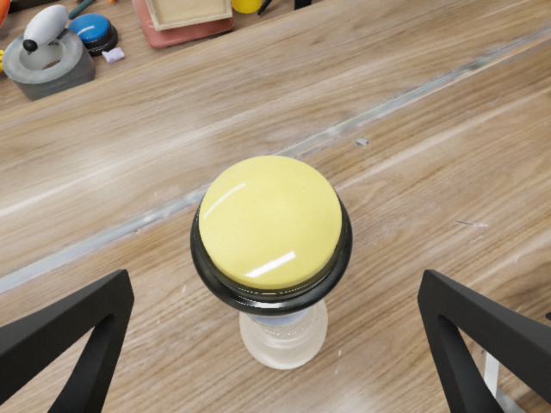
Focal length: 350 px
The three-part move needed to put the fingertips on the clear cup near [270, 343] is 0.2 inches to the left, 6.4 inches down and 4.3 inches forward.
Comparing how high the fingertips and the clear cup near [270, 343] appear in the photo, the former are higher.
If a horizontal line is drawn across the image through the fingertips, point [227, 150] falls above it.
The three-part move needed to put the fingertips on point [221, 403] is 2.1 inches to the left, 10.0 inches down and 4.5 inches forward.
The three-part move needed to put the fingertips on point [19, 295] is 11.3 inches to the left, 7.9 inches down and 8.0 inches forward.
